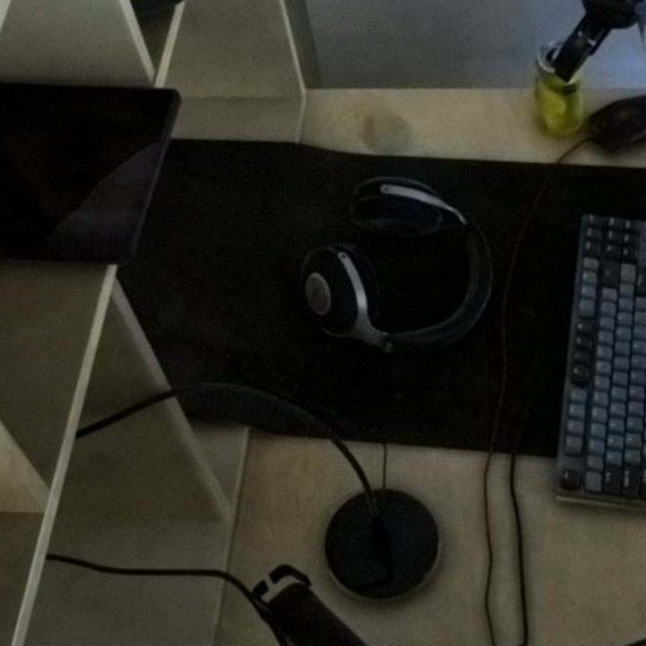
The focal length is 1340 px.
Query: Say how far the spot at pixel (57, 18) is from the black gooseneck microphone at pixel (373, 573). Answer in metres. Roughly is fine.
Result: 0.6
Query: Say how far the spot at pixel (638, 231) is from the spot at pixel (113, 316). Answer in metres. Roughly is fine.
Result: 0.7
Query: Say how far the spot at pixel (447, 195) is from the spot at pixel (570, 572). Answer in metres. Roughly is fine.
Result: 0.5
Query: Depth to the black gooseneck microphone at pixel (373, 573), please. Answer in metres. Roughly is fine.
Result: 1.4
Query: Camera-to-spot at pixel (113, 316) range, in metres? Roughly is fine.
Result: 1.1
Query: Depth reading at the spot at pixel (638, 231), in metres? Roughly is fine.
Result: 1.6
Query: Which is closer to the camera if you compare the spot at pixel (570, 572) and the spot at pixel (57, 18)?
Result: spot at pixel (57, 18)
